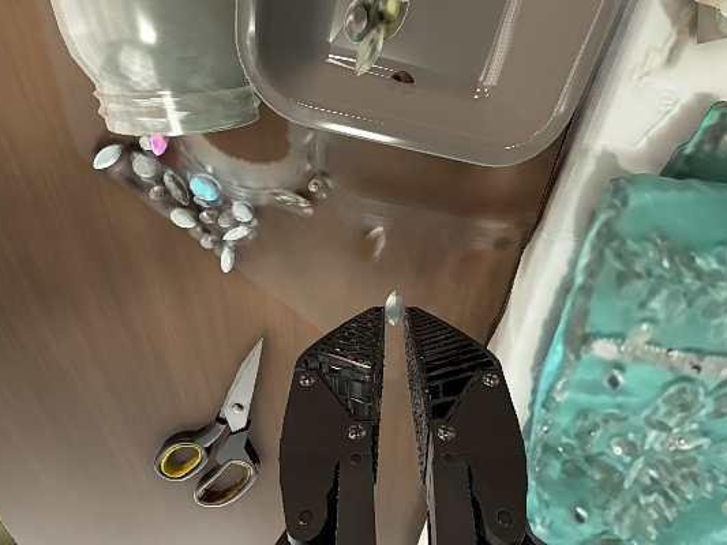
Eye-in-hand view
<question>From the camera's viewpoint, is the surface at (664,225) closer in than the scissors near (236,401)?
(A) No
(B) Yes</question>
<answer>B</answer>
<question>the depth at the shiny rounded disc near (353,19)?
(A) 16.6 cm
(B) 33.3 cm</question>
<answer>A</answer>
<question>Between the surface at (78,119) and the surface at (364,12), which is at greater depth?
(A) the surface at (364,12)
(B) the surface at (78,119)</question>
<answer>B</answer>
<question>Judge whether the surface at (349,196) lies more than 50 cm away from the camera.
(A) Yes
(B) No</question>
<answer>B</answer>
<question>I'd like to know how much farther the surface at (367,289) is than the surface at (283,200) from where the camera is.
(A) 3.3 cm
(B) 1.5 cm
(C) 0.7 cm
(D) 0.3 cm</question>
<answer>A</answer>
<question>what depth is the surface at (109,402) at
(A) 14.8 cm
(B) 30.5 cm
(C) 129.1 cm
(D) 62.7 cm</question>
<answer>B</answer>
